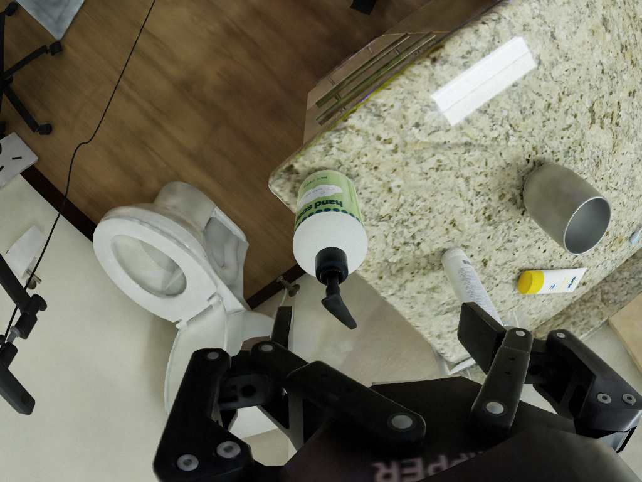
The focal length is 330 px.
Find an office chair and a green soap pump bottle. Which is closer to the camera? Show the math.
Office chair: at (27, 118), depth ≈ 93.2 cm
Green soap pump bottle: at (335, 198), depth ≈ 30.1 cm
Comparison: 30.1 < 93.2
Closer to the camera: green soap pump bottle
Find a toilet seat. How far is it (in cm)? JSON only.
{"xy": [120, 224], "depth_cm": 86.3}
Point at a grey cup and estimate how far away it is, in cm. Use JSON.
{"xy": [562, 196], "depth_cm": 29.7}
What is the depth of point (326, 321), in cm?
108.5
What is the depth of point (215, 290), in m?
1.01
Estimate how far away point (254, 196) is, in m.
1.30
